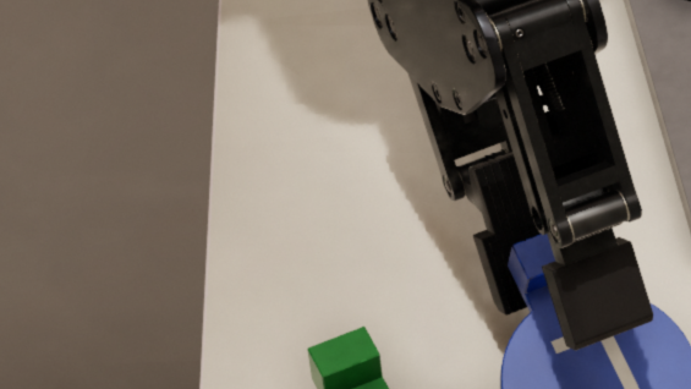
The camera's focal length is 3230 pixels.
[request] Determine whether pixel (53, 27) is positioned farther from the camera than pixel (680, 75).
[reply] yes
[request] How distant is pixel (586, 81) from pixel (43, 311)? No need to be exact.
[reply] 3 feet
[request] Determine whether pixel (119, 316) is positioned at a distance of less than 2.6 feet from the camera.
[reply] no
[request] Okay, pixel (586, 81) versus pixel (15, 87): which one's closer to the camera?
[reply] pixel (586, 81)
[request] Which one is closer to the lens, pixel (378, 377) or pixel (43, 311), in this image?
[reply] pixel (378, 377)
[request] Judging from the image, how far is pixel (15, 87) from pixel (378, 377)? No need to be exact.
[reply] 2 feet
